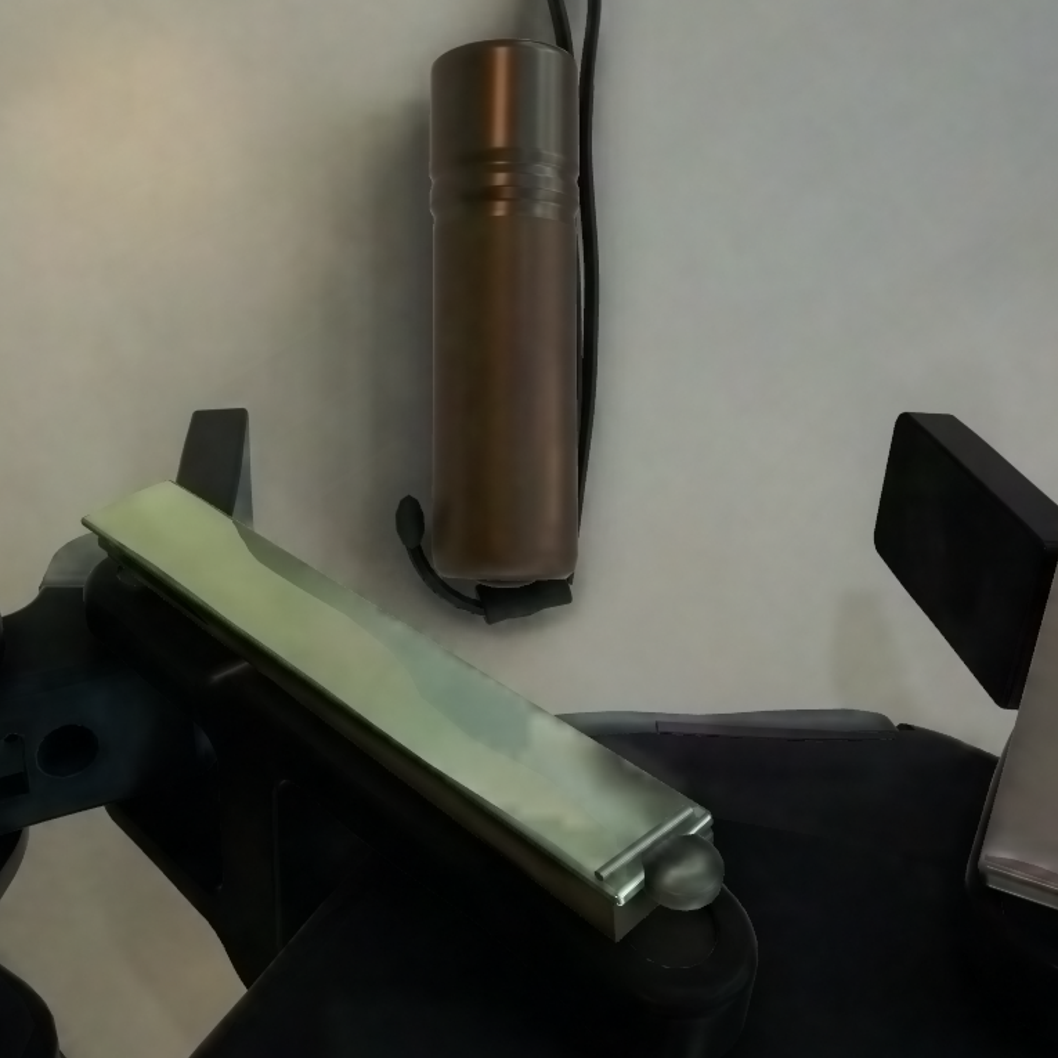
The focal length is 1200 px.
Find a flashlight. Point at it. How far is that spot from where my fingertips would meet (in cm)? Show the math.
Where the fingertips would meet: pixel (558, 437), depth ≈ 17.3 cm
Flashlight: pixel (535, 405), depth ≈ 19.8 cm
Ahead = object depth - fingertip depth = 19.8 - 17.3 = 2.5 cm
Right of the fingertips ≈ -0.1 cm
Down from the fingertips ≈ -0.4 cm
Total distance = √(ahead² + right² + down²) = √(2.5² + (-0.1)² + (-0.4)²) = 2.5 cm
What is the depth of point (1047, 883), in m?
0.070
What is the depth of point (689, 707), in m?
0.217
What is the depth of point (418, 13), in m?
0.233
